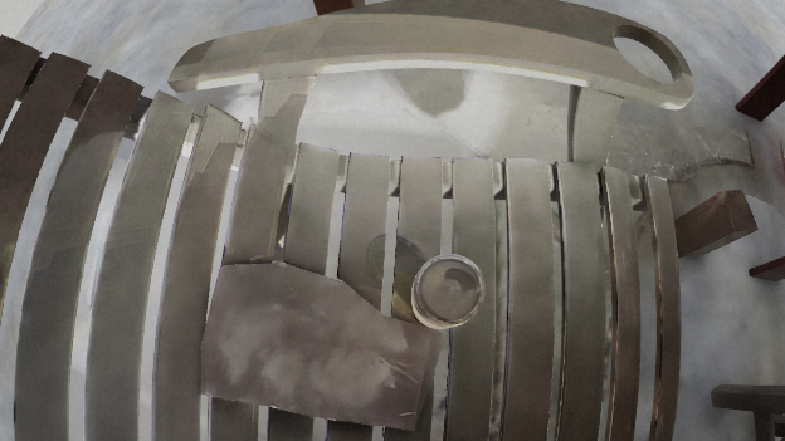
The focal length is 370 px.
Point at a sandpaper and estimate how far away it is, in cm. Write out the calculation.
Pixel: (313, 349)
Endpoints: (308, 415), (335, 279)
Span in the image = sqrt((335 - 308)**2 + (415 - 279)**2) = 139 px
Real span ~ 14.0 cm
Depth = focal length * real span / span in the image = 370 * 14.0 / 139 = 37.3 cm
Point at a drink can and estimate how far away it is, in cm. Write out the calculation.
Pixel: (450, 290)
Endpoints: (411, 291), (485, 291)
Span in the image = 485 - 411 = 74 px
Real span ~ 5.6 cm
Depth = focal length * real span / span in the image = 370 * 5.6 / 74 = 28.0 cm
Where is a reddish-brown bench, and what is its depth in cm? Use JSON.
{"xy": [780, 268], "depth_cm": 52.1}
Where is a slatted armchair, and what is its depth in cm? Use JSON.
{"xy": [448, 25], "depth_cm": 24.0}
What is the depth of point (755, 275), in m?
0.612
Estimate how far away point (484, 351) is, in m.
0.357
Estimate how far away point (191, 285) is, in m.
0.293
